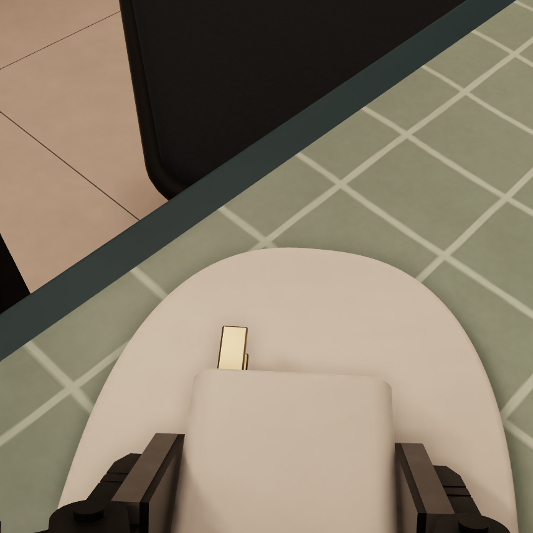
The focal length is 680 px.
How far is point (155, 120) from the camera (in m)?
0.703
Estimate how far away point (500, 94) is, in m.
0.284
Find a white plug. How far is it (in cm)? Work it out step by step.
Pixel: (271, 451)
Edge pixels: (180, 464), (395, 464)
Apparent span = 395 - 180 = 215 px
Real span ≈ 4.5 cm
Distance = focal length · real span / apparent span = 680 · 4.5 / 215 = 14.2 cm
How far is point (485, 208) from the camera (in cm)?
24.3
